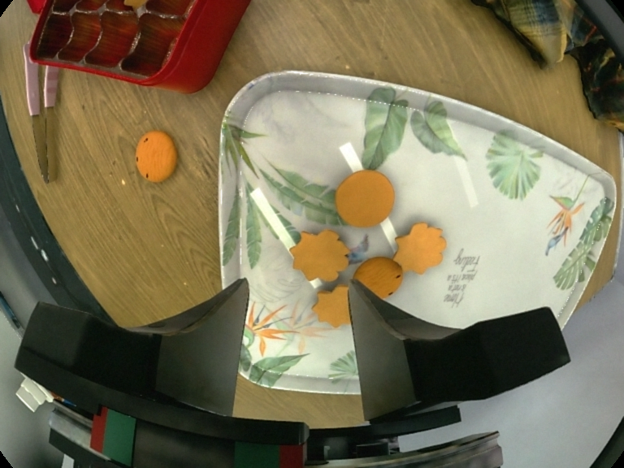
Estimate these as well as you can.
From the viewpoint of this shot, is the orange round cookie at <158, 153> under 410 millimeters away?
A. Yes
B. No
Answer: A
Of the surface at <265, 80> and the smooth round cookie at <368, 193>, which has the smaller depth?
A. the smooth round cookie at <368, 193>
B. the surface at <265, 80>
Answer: B
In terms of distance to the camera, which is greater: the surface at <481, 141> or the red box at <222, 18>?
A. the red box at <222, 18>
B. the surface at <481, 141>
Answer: B
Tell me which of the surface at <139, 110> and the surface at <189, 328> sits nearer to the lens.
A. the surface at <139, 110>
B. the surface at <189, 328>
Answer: B
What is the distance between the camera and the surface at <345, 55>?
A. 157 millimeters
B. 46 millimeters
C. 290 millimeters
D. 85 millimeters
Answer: A
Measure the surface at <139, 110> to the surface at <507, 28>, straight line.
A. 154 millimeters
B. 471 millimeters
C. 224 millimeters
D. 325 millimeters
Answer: D
